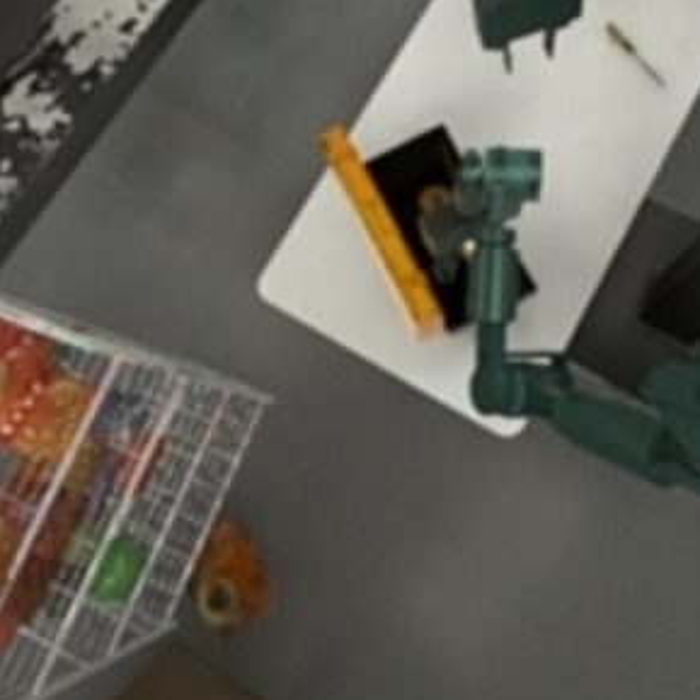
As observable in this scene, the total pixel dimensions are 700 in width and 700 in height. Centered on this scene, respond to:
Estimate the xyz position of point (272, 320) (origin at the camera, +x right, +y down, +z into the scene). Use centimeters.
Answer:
(-24.7, -11.0, 213.5)

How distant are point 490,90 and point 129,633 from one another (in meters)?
1.798

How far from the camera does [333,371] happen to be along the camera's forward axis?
6.813 ft

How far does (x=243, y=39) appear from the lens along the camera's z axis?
7.569ft

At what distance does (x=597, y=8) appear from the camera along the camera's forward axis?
4.303ft

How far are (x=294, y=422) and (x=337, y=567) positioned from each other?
429 mm

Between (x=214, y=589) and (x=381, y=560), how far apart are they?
0.473 metres

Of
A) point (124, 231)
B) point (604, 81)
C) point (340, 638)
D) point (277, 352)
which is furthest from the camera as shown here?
point (124, 231)

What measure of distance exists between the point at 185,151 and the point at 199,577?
136.6cm

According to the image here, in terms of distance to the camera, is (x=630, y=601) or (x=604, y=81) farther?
(x=630, y=601)

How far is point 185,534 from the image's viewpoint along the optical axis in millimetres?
2089

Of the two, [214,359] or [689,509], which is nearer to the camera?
[689,509]

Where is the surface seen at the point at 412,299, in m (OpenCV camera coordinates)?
(0.092, -0.082, 0.973)

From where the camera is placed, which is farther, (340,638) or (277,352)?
(277,352)

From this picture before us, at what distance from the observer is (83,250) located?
229.1 cm

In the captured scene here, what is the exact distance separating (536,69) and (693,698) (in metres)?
1.623

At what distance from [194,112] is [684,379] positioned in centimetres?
215.6

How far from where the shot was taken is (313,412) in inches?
81.48

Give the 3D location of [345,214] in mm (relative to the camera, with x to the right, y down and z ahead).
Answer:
(-11, -289, 1348)

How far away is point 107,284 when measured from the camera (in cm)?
225.6

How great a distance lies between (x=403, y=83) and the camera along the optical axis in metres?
1.366

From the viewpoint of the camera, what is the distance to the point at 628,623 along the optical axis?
6.030 feet

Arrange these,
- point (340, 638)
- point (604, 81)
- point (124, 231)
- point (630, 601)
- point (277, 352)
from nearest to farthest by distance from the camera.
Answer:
point (604, 81), point (630, 601), point (340, 638), point (277, 352), point (124, 231)
